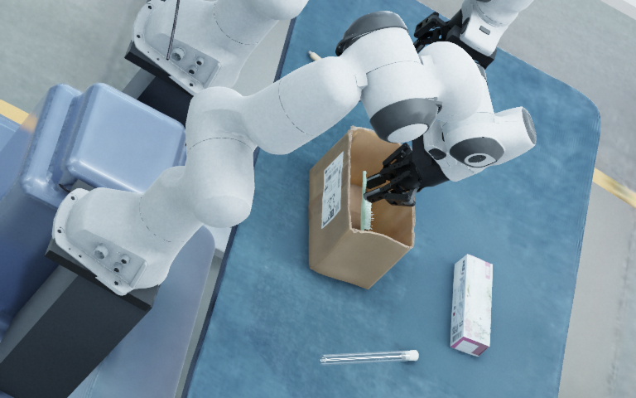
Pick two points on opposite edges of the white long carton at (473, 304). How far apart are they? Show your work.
True span: about 7.4 cm
Edge pixels: (452, 304), (491, 305)
Apparent span = sqrt((491 - 452)^2 + (305 - 304)^2) = 39 px
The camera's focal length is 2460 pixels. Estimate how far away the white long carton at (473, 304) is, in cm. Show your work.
Depth = focal length * true span / apparent span = 2460 * 7.4 / 39 = 466.8 cm
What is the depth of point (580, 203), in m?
4.99
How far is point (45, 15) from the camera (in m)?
5.55
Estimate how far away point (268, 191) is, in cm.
458.1
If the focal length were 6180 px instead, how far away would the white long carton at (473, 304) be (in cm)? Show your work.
Depth = focal length * true span / apparent span = 6180 * 7.4 / 39 = 1172.6 cm
